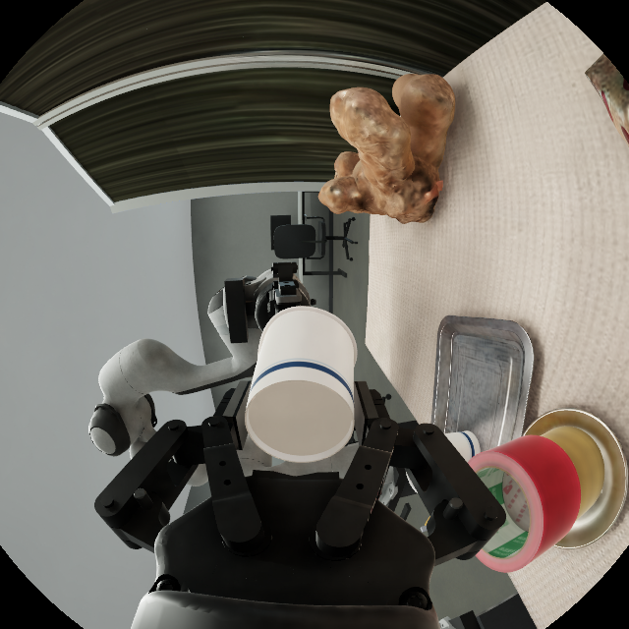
Find how much deeper the tray at (478, 394) is than the plate at (546, 424) in this image. Round it.

approx. 12 centimetres

Which sits closer to the camera, the white cup at (312, 373) or the spot at (407, 76), in this frame?

the white cup at (312, 373)

Estimate the distance between the camera and the red tape at (533, 456). Round it.

approx. 11 centimetres

Which is farther out, the spot at (375, 108) or the spot at (135, 490)?

the spot at (375, 108)

Distance between the plate at (546, 424) and the white cup at (312, 373) please
Round it.

approx. 23 centimetres

How far is the spot at (276, 285) from me, looking through this camera? Round it.

approx. 26 centimetres

I want to know how far the spot at (467, 466) is from the camera. Round it.

approx. 8 centimetres

What distance separates the spot at (319, 404) from the camera? Round it.

approx. 12 centimetres

